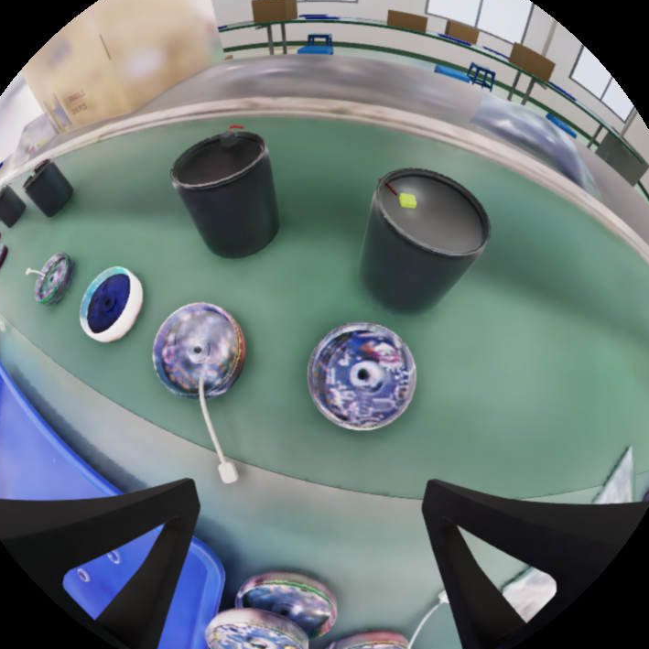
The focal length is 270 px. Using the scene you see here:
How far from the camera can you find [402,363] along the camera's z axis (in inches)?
6.05

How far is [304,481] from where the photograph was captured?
137mm

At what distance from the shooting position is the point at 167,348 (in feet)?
0.512

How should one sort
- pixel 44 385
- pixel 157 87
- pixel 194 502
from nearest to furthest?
pixel 194 502 < pixel 44 385 < pixel 157 87

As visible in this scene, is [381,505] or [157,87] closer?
[381,505]

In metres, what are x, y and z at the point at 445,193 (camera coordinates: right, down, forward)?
(0.070, -0.075, 0.129)

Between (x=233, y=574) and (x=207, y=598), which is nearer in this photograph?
(x=207, y=598)

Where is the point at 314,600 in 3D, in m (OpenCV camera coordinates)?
(-0.004, 0.170, 0.100)

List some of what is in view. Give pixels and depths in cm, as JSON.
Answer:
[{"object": "long pale side rail", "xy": [481, 145], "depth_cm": 27.0}, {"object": "black cylindrical container", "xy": [442, 244], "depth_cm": 11.4}]

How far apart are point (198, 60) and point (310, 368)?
2.880 feet

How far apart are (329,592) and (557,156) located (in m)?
0.669

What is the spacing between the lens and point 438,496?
0.065 meters

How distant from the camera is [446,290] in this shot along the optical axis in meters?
0.142

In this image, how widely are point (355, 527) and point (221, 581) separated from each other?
87mm

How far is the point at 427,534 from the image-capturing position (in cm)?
12.4

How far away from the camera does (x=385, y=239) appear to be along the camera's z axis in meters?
0.122

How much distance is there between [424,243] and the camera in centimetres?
11.4

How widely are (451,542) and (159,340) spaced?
18.7 cm
